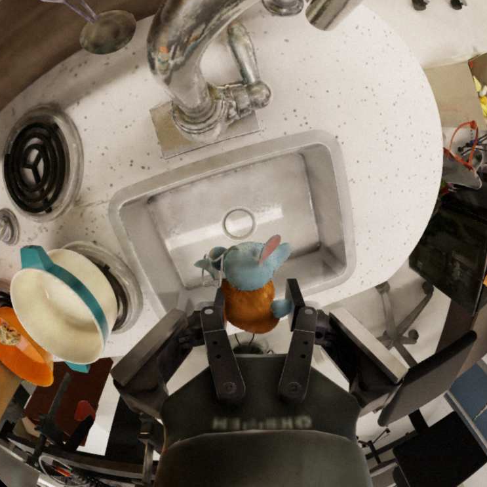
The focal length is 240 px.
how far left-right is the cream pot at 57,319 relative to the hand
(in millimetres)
Left by 255 mm
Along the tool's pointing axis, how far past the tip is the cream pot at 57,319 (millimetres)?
~20 mm
